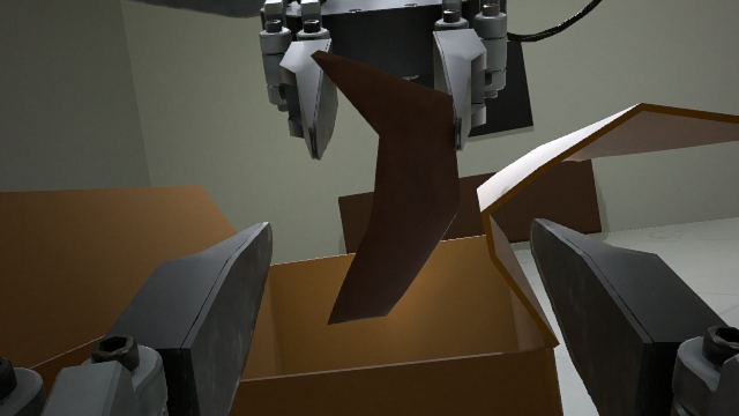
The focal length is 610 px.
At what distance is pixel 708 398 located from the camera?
0.068 m

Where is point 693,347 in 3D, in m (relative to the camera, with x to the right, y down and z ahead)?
(0.039, 0.017, 0.074)

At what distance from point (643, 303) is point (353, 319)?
7.9 cm

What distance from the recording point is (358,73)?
130 mm

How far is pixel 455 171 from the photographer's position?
0.449 ft

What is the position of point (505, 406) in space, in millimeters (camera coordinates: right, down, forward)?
(77, 112, 345)

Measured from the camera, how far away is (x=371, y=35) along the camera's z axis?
21.1cm

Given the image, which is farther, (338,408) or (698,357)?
(338,408)

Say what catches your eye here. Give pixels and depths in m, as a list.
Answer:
- dark brown angular slab [393,109]: 0.130 m

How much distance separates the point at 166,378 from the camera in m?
0.080

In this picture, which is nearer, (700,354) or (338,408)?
(700,354)

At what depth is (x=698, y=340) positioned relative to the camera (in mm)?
75

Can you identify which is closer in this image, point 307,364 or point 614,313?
point 614,313

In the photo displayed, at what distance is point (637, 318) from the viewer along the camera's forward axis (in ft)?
0.272

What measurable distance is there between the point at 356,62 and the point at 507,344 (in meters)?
0.952

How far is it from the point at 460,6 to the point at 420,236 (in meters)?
0.086

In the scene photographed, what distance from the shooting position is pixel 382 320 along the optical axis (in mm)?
1054

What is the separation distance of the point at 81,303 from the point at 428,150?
0.588 meters
